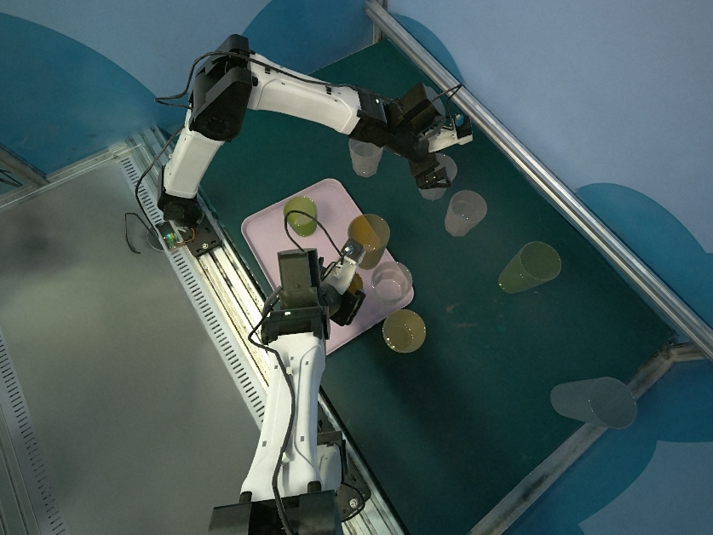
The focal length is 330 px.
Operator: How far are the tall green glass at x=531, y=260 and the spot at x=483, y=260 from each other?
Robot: About 109 millimetres
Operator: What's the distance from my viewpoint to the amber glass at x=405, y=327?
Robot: About 722 millimetres
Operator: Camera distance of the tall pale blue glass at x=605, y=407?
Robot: About 605 millimetres
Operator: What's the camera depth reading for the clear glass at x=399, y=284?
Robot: About 753 millimetres
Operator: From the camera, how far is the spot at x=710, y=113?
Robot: About 489 millimetres
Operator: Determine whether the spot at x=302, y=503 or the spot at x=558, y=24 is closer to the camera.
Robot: The spot at x=302, y=503
